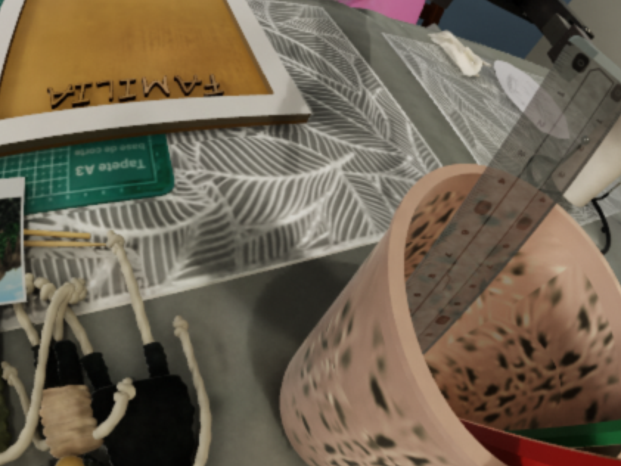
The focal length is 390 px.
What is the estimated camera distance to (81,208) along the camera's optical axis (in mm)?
183

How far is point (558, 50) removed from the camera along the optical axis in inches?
4.79

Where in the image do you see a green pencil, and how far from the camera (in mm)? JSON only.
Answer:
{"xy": [598, 434], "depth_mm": 70}

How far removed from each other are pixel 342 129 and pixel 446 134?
114 millimetres

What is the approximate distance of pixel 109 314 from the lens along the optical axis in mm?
162

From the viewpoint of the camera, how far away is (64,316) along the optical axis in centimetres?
14.8

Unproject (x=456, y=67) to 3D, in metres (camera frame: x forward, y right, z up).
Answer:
(0.447, 0.183, 0.214)

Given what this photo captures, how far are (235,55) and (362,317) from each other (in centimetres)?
26.6

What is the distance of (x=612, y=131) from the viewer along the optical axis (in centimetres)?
26.8

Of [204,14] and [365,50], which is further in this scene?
[365,50]

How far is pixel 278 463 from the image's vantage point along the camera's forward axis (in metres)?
0.150

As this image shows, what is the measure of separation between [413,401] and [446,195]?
0.062m

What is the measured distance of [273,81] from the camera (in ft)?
0.893

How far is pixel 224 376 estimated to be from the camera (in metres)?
0.166

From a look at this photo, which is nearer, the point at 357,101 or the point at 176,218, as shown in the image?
the point at 176,218

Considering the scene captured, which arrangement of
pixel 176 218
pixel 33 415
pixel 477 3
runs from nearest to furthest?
pixel 33 415
pixel 176 218
pixel 477 3

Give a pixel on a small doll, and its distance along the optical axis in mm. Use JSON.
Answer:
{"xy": [67, 422], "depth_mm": 118}

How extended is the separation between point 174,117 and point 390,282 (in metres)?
0.195

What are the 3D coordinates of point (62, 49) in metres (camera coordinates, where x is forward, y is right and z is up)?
(0.228, -0.187, 0.128)
